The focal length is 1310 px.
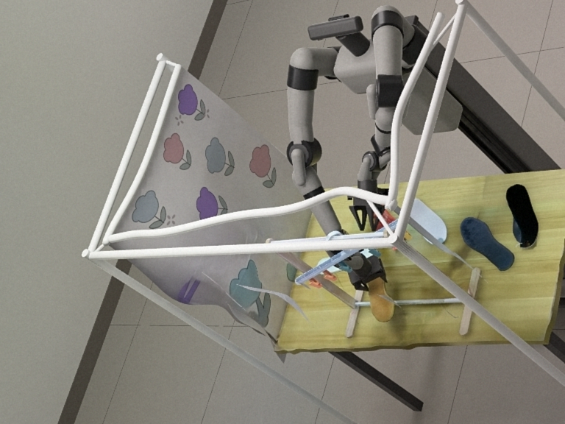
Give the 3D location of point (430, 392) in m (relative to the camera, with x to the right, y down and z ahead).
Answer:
(0.529, 0.648, 4.710)

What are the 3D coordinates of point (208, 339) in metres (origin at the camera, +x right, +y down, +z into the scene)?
(-0.315, 0.544, 5.589)

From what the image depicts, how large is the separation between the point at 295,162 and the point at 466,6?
0.760 metres

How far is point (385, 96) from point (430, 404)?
1.644 metres

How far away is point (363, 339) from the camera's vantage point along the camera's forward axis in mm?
4010

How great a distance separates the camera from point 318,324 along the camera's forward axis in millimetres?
4162

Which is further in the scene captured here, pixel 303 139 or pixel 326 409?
pixel 326 409

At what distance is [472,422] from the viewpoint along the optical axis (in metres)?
4.532

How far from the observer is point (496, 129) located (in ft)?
13.496

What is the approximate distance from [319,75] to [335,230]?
17.69 inches

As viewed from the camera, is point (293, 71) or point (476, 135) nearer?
point (293, 71)

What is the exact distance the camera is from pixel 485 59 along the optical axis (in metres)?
5.358

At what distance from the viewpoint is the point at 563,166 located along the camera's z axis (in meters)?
4.829

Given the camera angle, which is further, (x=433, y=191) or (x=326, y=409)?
(x=326, y=409)

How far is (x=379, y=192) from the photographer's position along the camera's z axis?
12.384ft

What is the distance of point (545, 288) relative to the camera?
367.6 cm

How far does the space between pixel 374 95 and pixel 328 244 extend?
1.600ft
